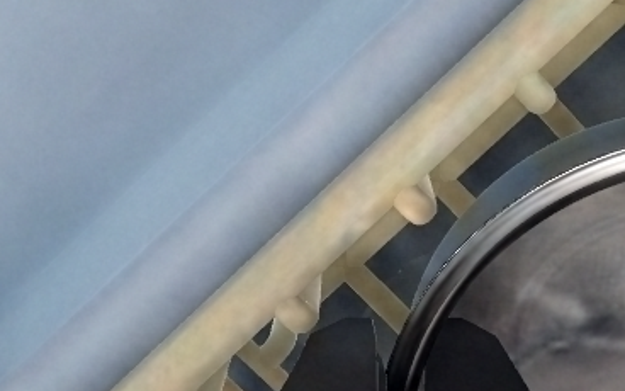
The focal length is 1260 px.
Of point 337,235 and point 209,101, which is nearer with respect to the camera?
point 337,235

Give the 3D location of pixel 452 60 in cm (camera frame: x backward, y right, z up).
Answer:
(-19.4, 2.2, 2.1)

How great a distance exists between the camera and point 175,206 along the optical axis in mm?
209

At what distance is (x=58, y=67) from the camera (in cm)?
25.2

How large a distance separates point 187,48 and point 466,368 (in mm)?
94

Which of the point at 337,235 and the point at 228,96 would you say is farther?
the point at 228,96

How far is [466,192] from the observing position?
0.807 ft

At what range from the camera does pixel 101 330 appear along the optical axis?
0.669 ft

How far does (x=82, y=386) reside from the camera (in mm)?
206

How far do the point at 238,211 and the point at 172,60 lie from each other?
0.060 meters

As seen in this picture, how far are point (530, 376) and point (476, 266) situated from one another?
0.047m

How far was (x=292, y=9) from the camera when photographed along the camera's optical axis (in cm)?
23.9

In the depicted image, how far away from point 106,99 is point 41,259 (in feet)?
0.111

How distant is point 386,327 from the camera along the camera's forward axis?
26.4cm

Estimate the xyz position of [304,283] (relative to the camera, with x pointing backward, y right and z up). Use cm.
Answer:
(-19.5, -0.1, -1.3)

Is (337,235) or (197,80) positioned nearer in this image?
(337,235)

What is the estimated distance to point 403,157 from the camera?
0.189 meters
